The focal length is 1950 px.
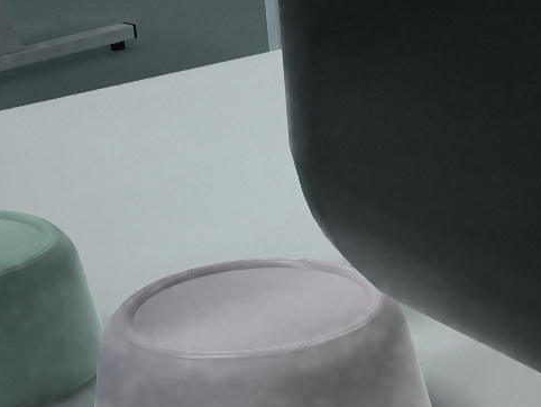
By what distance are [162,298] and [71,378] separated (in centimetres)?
6.7

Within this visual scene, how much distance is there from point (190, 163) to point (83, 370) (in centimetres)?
27.2

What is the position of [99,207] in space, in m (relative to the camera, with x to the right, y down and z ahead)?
(-0.080, 0.002, 0.909)

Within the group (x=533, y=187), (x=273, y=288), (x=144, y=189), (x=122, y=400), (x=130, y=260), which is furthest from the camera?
(x=144, y=189)

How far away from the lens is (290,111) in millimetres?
357

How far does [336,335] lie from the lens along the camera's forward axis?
23.72 inches

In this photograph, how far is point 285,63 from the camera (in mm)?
355

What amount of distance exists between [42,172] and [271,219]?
0.508ft

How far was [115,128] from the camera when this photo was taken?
3.408 feet

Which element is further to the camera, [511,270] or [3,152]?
[3,152]

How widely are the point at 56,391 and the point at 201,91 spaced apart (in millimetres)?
426

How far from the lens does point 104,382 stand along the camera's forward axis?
62.3 centimetres

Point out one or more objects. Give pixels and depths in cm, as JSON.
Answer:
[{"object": "pink bowl", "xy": [257, 396], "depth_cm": 59.1}]

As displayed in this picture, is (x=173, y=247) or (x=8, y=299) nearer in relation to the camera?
(x=8, y=299)

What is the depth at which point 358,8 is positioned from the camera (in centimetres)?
32.3

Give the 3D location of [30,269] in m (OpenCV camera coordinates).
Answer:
(-0.085, 0.023, 0.693)

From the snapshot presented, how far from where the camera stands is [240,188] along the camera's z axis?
0.918 meters

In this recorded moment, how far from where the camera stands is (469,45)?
0.297 metres
